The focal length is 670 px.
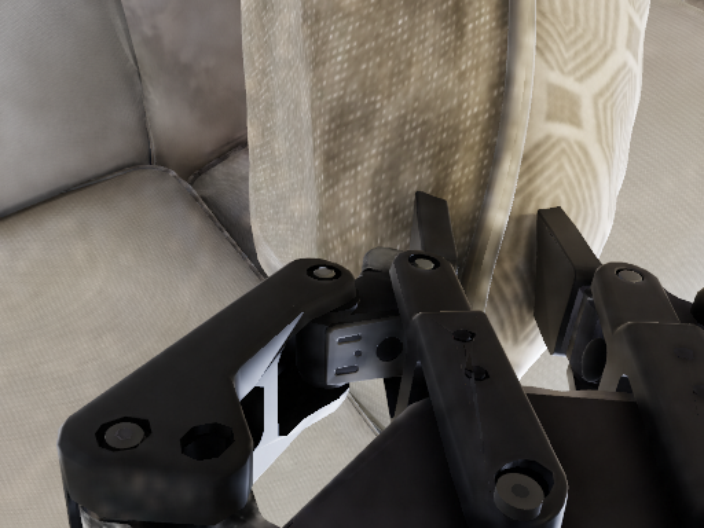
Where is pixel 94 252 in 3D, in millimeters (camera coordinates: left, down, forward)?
(235, -11, 613)

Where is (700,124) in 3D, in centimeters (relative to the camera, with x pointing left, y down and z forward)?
(-44.8, -17.9, 86.5)

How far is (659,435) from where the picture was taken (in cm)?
8.4

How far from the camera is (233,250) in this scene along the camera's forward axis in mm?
677

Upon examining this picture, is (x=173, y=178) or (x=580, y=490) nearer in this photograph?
(x=580, y=490)

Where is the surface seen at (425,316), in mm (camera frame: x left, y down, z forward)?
(-11, 8, 99)

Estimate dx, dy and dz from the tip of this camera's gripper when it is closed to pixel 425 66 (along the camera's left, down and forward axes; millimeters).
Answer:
(13, -42, 3)

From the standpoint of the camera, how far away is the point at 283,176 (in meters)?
0.27

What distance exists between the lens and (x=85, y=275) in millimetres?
596

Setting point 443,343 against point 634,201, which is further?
point 634,201

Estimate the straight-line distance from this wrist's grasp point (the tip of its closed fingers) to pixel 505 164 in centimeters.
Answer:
2.1

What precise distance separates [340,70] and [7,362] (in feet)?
1.54

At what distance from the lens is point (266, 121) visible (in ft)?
0.95

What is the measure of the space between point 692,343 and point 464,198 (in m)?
0.07

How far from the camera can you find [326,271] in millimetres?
118

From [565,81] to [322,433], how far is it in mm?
481

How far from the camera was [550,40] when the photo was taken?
16.8 cm

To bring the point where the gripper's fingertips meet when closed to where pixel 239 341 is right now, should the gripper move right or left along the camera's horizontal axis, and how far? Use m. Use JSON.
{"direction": "left", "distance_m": 0.048}

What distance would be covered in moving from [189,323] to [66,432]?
21.01 inches

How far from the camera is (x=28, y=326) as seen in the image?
1.838 ft

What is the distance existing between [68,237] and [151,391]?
0.58 m

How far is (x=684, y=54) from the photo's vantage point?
939 millimetres

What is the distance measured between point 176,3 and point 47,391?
373 millimetres

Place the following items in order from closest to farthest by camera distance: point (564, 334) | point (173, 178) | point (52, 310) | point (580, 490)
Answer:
point (580, 490), point (564, 334), point (52, 310), point (173, 178)

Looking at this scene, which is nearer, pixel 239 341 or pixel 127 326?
pixel 239 341

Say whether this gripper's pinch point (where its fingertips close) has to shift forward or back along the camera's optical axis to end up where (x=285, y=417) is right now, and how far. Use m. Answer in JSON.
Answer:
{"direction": "back", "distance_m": 0.050}

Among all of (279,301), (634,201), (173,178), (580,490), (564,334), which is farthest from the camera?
(634,201)
